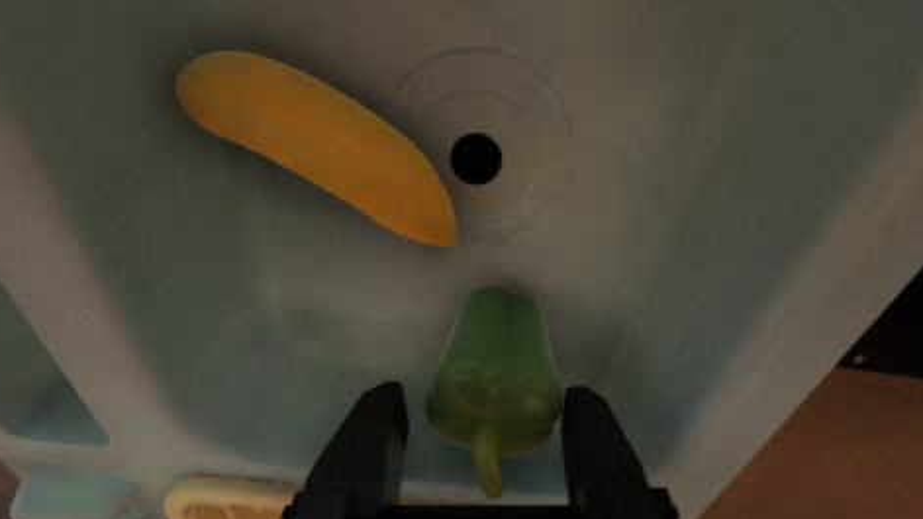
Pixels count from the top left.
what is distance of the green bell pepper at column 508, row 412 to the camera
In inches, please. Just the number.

5

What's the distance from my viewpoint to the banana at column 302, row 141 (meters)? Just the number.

0.11

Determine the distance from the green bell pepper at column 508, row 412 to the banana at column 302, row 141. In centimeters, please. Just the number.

10

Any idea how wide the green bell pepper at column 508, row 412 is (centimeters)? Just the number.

4

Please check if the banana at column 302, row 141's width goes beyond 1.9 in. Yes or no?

No

